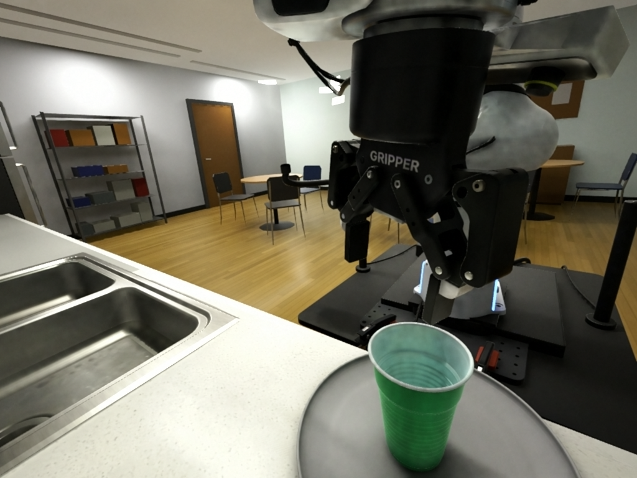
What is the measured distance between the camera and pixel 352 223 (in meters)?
0.25

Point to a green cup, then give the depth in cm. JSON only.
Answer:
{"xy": [411, 353], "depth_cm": 31.7}

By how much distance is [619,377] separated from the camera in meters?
0.48

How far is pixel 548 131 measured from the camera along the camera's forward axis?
44.8 centimetres

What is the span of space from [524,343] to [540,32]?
1.850 ft

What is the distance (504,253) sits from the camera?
0.15 m

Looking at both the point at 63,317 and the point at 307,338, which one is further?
the point at 63,317

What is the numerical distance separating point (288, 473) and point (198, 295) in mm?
459

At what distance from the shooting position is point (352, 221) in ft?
0.81

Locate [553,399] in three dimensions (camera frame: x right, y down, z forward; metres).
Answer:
(0.360, 0.246, 0.443)

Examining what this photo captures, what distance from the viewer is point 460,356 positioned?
278 mm

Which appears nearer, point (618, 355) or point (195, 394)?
point (195, 394)

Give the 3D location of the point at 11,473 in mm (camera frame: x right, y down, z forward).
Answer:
(-329, 251, 311)

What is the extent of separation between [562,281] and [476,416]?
0.67 metres

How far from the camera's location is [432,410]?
0.792 feet

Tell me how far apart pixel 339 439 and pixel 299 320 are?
383 millimetres

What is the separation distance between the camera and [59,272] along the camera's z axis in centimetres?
94.0

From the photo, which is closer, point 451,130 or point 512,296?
point 451,130
